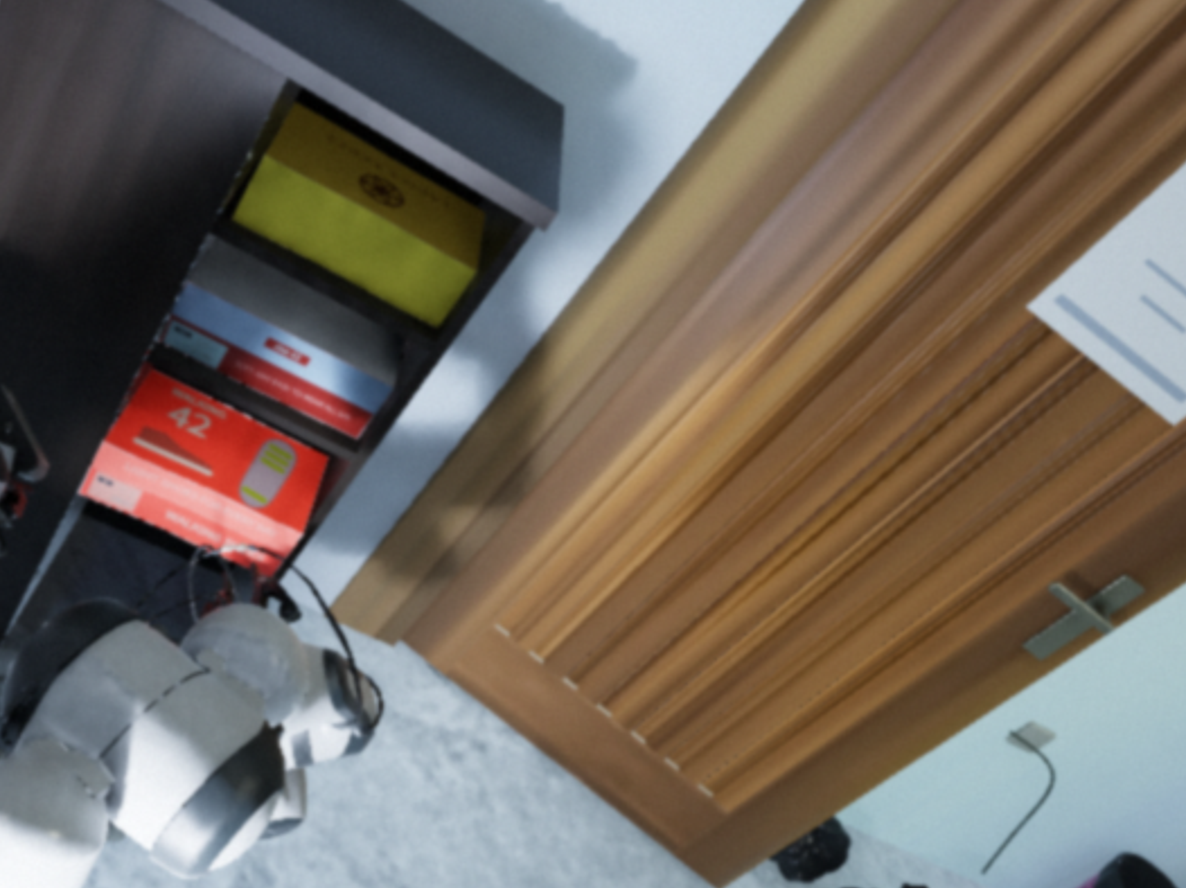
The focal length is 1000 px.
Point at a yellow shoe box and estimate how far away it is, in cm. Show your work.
Pixel: (379, 201)
Opposite edges: (262, 159), (473, 277)
Apparent size = √((473 − 262)² + (277 − 159)²) = 242 px
Physical size ≈ 28.5 cm
Depth = focal length × physical size ÷ apparent size = 1000 × 28.5 ÷ 242 = 117.8 cm
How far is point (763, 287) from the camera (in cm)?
156.9
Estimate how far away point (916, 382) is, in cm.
155.6
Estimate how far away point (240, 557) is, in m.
1.418
